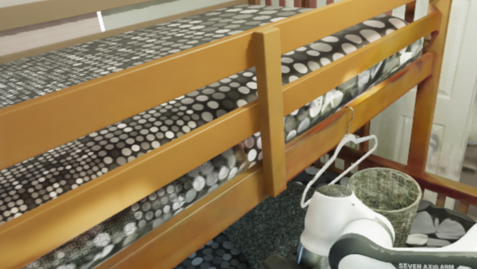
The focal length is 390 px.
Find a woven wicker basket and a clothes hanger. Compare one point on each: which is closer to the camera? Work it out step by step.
Woven wicker basket: pixel (411, 208), depth ≈ 143.2 cm
Clothes hanger: pixel (350, 138), depth ≈ 118.9 cm
Depths: 118.9 < 143.2
Closer to the camera: clothes hanger
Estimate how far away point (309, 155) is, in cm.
103.9
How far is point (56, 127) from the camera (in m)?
0.516
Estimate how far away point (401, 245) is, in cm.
158.1
